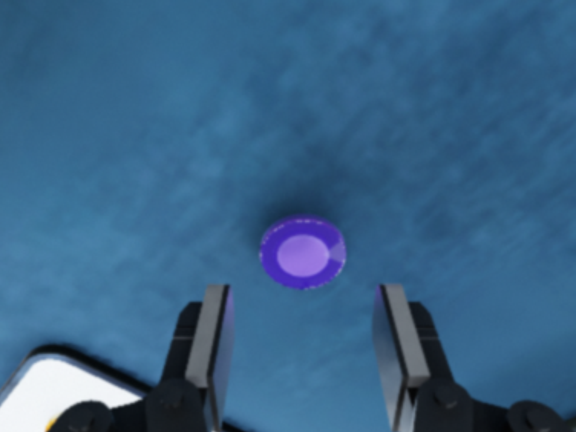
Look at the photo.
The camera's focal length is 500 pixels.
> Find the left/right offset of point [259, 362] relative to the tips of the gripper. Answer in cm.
1.7cm to the left
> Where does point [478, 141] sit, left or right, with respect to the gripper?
right
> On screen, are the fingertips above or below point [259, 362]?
above
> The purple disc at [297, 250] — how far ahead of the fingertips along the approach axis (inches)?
1.1in
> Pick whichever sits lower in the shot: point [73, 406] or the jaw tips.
point [73, 406]
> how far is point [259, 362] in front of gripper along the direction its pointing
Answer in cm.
3.5cm
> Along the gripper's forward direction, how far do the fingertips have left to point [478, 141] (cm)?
3.5cm
